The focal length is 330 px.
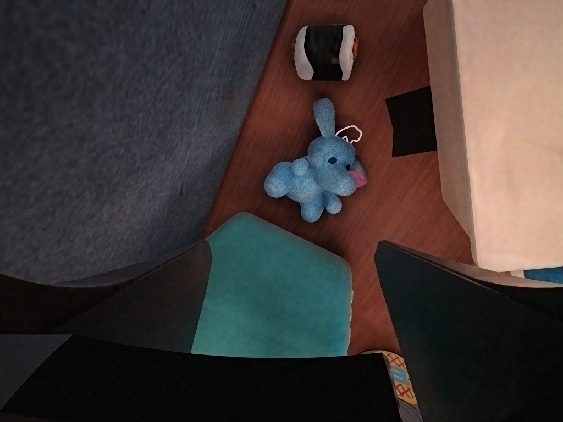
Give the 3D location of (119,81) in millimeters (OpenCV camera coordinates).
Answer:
(-58, -47, 119)

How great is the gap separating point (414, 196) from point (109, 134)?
0.696 ft

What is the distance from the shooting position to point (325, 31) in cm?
21.0

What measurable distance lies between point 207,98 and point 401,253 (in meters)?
0.14

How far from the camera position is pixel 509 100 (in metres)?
0.13

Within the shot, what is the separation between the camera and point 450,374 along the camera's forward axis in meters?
0.08

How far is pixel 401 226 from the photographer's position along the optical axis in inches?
10.40

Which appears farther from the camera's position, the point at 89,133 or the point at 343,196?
the point at 343,196

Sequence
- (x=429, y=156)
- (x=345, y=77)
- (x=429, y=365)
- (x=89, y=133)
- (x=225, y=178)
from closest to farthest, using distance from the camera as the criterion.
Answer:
(x=429, y=365)
(x=89, y=133)
(x=345, y=77)
(x=429, y=156)
(x=225, y=178)

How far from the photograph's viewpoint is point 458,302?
0.08m

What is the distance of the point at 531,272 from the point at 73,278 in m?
0.27

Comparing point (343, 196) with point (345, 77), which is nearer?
point (345, 77)

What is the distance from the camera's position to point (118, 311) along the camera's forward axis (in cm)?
6.5

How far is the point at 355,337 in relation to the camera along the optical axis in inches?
12.15

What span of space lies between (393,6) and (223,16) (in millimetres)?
122

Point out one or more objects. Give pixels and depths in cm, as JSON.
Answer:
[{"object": "blue stuffed animal", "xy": [290, 179], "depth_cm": 23.2}]

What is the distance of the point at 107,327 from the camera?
6.1 centimetres

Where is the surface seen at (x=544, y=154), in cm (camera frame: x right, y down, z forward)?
(11.0, -2.4, 13.8)
